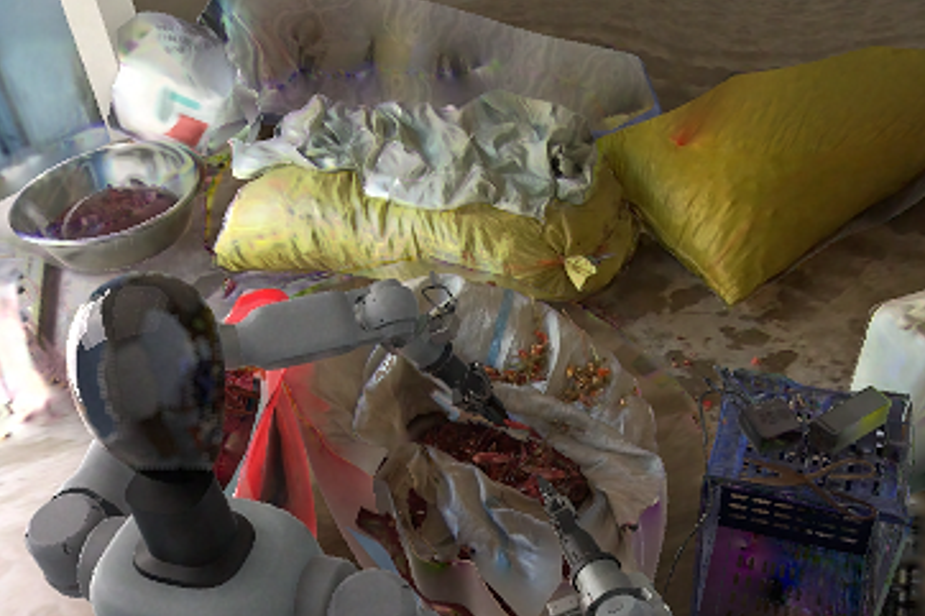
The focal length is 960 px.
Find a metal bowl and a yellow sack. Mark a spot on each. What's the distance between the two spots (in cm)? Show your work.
Metal bowl: pixel (149, 236), depth ~ 305.8 cm
Yellow sack: pixel (272, 236), depth ~ 294.8 cm
Offset in the image plane ~ 40.6 cm
Depth offset = 305.8 - 294.8 = 11.0 cm
Distance = sqrt(offset in the image plane**2 + depth offset**2) = sqrt(40.6**2 + 11.0**2) = 42.1 cm
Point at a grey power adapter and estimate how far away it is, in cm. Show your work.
Pixel: (831, 428)
Opposite edges: (812, 442), (886, 398)
Size in pixels = sqrt((886 - 812)**2 + (442 - 398)**2) = 86 px
True size ~ 14.1 cm
Depth = focal length * true size / size in pixels = 960 * 14.1 / 86 = 157.4 cm
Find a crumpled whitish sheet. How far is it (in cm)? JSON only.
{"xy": [519, 131], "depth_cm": 283.9}
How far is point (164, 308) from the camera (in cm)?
91.8
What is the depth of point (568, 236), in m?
2.576
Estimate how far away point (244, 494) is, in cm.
165.1
